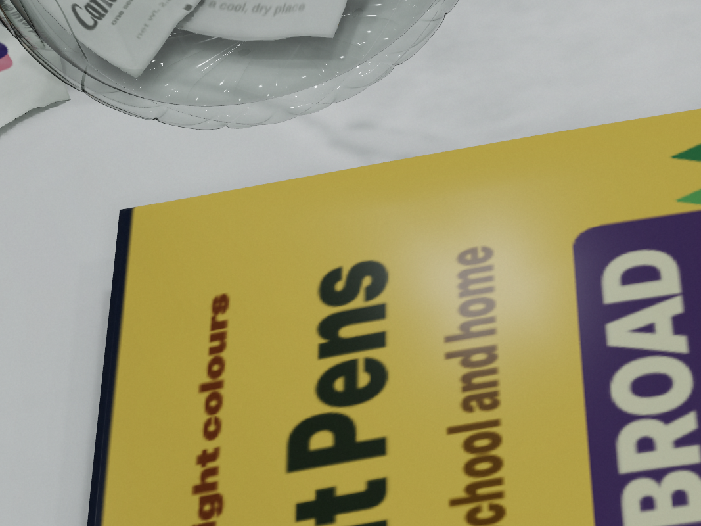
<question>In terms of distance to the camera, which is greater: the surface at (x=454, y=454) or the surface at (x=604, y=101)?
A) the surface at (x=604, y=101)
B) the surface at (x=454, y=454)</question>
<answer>A) the surface at (x=604, y=101)</answer>
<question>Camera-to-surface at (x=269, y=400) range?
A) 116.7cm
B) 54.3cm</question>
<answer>B) 54.3cm</answer>
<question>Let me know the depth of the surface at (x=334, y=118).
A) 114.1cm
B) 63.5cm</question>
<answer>B) 63.5cm</answer>
